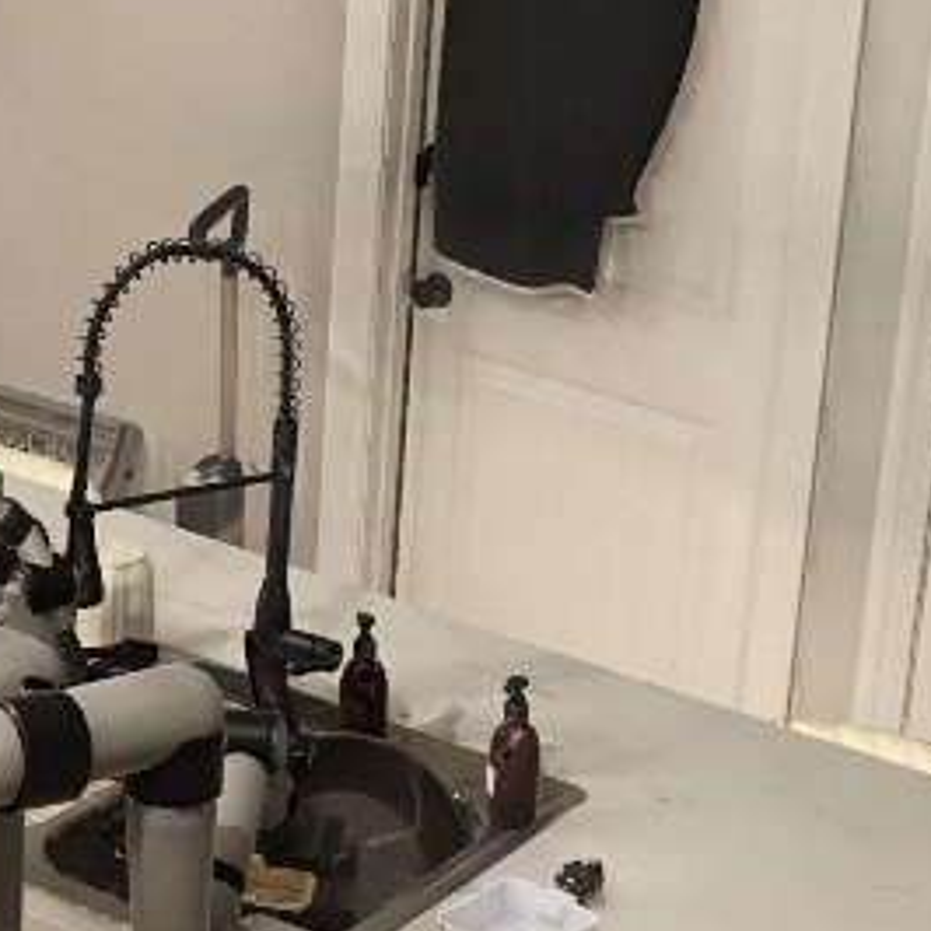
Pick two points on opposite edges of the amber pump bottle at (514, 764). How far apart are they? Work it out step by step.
Actual span ≈ 11.7 cm
Opposite edges: (514, 725), (514, 829)
Apparent span = 829 − 725 = 104 px
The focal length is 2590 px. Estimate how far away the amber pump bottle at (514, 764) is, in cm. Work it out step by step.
Distance = focal length × actual span ÷ apparent span = 2590 × 11.7 ÷ 104 = 291.4 cm
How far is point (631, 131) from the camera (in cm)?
434.8
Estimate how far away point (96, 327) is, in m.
2.785
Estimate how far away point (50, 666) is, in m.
2.225
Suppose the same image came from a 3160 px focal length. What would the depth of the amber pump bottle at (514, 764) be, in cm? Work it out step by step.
Distance = focal length × actual span ÷ apparent span = 3160 × 11.7 ÷ 104 = 355.5 cm
